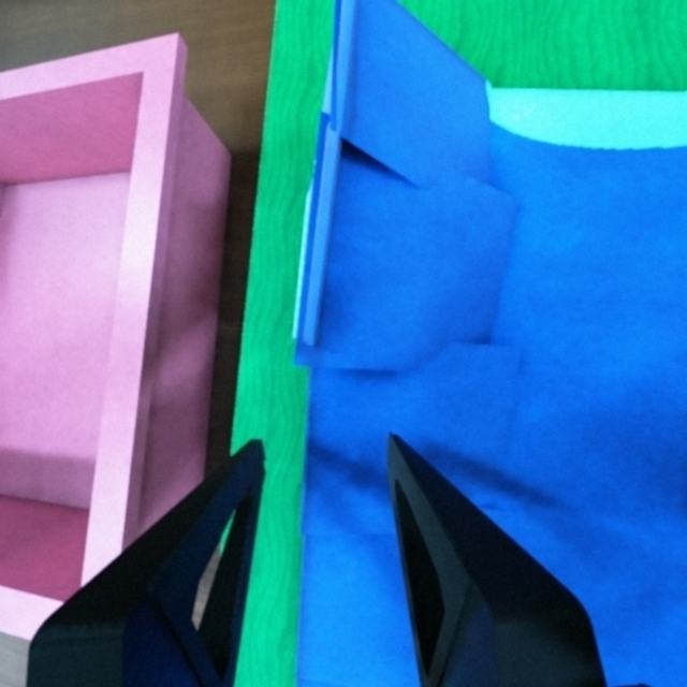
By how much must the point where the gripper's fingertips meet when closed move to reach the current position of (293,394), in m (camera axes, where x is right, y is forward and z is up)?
(-0.019, 0.041, 0.012)

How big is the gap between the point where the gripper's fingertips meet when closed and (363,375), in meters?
0.030

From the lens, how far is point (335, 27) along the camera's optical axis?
7.5cm

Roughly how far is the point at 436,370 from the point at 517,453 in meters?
0.048

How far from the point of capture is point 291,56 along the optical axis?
0.156 m

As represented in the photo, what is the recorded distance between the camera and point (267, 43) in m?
0.252

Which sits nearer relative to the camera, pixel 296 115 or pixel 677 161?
pixel 677 161

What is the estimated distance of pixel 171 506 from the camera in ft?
0.616

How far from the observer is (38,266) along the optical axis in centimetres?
27.1

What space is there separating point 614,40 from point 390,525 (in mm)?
236

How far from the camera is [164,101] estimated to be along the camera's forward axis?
164mm

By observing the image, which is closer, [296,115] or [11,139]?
[296,115]

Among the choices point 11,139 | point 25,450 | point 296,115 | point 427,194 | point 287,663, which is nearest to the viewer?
point 427,194

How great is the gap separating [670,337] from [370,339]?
0.117 meters

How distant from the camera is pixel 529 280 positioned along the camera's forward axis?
0.115 m

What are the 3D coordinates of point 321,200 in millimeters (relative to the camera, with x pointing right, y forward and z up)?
(-6, 79, 42)

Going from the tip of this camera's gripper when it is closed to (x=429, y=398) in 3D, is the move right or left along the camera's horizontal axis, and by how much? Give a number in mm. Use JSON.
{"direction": "right", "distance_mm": 40}

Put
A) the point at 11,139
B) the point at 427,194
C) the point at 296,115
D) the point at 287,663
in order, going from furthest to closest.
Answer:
the point at 11,139
the point at 296,115
the point at 287,663
the point at 427,194

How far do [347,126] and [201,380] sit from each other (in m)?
0.200

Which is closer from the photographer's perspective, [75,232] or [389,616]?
[389,616]

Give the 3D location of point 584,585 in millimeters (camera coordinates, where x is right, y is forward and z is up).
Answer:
(91, 102, -91)

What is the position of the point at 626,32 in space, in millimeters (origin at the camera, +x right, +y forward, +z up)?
(128, 123, 141)

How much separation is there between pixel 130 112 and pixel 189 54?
0.448 ft

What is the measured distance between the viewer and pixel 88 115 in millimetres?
202

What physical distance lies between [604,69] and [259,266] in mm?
186

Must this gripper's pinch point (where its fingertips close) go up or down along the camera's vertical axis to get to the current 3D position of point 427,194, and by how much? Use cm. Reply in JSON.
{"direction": "up", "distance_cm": 9.1}

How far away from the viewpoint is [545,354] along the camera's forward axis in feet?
0.366
